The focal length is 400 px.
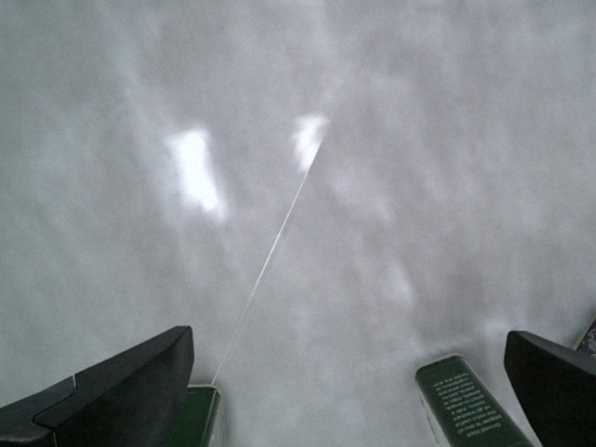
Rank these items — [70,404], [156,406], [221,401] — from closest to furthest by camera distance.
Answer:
[70,404] < [156,406] < [221,401]

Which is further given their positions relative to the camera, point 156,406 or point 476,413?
point 476,413

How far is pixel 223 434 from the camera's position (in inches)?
9.39

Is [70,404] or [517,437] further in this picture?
[517,437]

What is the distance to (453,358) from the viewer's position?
0.759 ft

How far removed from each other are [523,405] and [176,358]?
3.22 inches

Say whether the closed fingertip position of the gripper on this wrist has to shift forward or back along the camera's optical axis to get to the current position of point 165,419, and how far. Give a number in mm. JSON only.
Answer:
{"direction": "back", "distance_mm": 18}

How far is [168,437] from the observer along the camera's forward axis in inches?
3.53

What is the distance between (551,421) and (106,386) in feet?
0.292

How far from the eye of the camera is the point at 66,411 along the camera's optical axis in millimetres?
60

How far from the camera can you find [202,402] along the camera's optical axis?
21.8 cm

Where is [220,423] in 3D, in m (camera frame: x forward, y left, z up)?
(0.230, 0.044, -0.114)

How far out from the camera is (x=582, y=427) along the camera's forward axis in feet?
0.252

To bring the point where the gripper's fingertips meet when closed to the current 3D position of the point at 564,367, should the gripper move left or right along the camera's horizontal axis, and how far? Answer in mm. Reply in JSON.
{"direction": "right", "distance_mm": 41}

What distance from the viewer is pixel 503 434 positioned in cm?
17.4

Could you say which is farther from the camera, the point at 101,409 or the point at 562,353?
the point at 562,353

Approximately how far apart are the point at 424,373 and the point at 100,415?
0.662ft

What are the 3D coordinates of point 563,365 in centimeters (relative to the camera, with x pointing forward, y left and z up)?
(8.2, -5.4, -2.9)

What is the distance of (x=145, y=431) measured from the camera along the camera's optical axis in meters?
0.080

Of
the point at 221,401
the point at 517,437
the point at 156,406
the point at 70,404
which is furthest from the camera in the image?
the point at 221,401

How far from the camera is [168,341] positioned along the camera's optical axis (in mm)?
92

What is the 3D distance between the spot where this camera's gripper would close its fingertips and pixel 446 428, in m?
0.121

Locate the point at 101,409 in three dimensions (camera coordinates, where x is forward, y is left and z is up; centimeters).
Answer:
(6.5, 3.2, -3.0)

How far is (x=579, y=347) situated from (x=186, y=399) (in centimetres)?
22.7

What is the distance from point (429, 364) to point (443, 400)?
3.1 cm

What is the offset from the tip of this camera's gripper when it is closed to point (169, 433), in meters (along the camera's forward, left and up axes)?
(-0.016, 0.041, -0.013)
